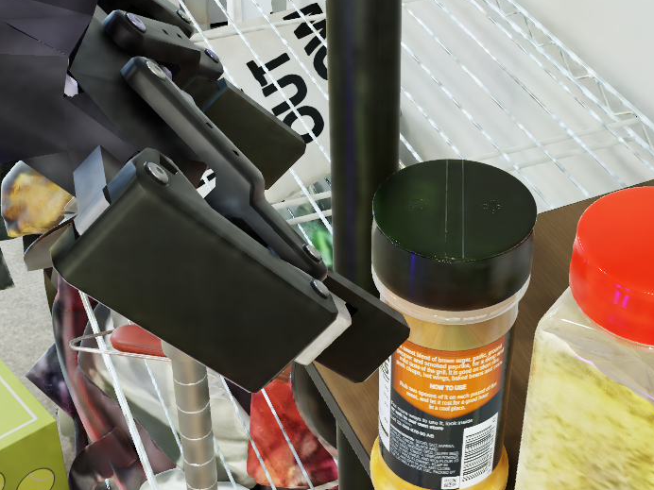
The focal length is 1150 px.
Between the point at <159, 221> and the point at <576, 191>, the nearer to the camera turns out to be the point at <159, 221>.
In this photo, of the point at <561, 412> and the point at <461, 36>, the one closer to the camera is the point at <561, 412>.
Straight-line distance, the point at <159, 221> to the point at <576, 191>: 0.865 m.
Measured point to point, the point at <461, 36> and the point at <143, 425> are 0.642 m apart.
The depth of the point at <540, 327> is 0.370 m.
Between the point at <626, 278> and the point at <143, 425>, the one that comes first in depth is the point at <626, 278>.
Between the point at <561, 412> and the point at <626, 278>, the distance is 0.064 m.
